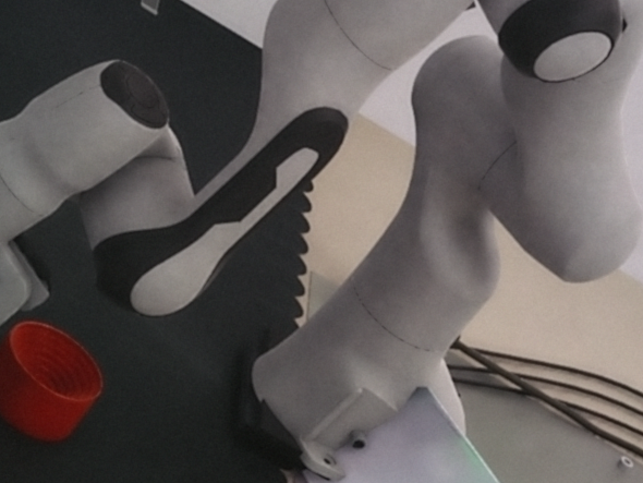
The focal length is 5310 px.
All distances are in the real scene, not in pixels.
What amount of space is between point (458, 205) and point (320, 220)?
0.474 m

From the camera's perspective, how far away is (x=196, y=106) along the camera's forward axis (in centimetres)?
518.0

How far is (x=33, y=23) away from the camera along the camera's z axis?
16.757 feet

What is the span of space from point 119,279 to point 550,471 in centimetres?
78.4

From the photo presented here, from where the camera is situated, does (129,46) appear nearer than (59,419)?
No

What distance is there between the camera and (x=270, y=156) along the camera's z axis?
436.5cm

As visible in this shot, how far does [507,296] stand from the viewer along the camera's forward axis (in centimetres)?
527.4

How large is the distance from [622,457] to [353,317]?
501 mm

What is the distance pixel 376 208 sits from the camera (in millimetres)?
5245

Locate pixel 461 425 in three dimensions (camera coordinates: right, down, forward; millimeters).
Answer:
(128, 168, 4839)

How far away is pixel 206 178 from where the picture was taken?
200.37 inches

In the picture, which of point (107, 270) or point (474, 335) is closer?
point (107, 270)

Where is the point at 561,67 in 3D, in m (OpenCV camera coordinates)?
(0.197, -0.143, 4.353)

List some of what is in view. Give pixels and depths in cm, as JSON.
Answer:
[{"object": "red flask stand", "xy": [34, 353], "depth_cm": 462.9}]

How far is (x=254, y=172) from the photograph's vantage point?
437.1cm

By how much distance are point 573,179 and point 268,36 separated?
14.00 inches

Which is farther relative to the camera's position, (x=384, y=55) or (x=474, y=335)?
(x=474, y=335)

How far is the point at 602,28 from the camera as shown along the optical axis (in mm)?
4342
